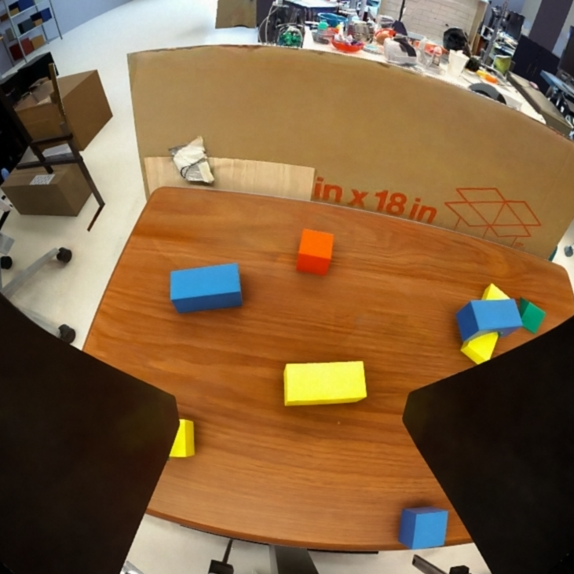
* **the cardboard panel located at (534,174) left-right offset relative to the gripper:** Right: 12.5 inches.
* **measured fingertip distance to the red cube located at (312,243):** 8.3 inches.
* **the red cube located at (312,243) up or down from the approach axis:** Up.
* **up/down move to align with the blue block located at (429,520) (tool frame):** Down: 5.8 inches.
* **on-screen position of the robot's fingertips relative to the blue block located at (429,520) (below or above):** Above.
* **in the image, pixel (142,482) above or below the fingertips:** Below.
